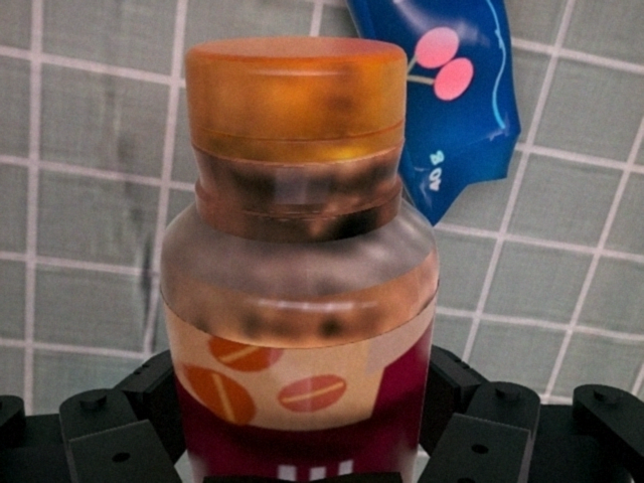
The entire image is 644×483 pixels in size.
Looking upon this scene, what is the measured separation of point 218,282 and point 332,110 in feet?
0.104

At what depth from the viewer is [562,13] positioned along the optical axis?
206 millimetres

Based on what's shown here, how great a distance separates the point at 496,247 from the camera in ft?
0.769

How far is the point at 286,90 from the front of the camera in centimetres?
7.5

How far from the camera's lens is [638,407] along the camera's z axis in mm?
102

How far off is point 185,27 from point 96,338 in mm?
131

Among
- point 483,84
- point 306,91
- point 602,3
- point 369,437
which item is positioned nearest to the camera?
point 306,91

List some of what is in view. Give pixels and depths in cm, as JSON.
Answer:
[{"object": "red coffee bottle", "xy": [347, 271], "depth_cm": 8.4}]

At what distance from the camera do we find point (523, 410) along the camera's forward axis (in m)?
0.101

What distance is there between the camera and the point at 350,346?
0.086 m

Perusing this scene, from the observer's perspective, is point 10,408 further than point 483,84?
No

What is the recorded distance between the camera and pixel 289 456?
94 mm

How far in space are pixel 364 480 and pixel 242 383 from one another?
0.025 meters

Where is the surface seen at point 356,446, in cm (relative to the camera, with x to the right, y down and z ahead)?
(0.6, 3.7, 9.6)

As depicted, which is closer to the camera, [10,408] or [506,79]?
[10,408]

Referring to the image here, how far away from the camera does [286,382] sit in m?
0.087

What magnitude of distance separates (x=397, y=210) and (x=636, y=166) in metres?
0.183

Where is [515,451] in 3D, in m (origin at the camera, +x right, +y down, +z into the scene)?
(0.028, 0.031, 0.079)
